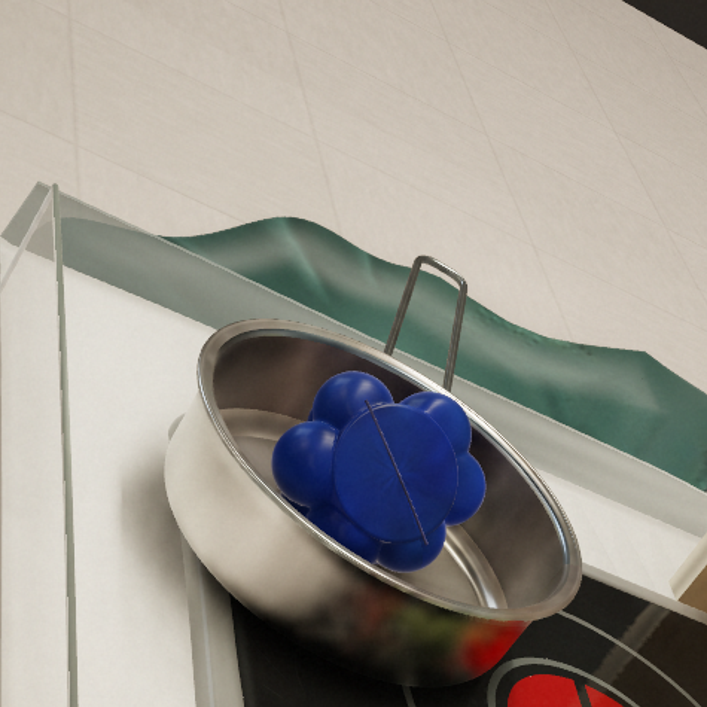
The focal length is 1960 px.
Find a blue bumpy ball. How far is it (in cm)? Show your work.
Position in the image: (413, 491)
Opposite edges: (312, 404), (460, 523)
Apparent size = √((460 − 312)² + (523 − 404)²) = 190 px
True size ≈ 4.2 cm
Depth = focal length × true size / apparent size = 1960 × 4.2 / 190 = 43.3 cm
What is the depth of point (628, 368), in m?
2.163
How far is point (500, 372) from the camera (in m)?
1.716
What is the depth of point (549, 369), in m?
1.900
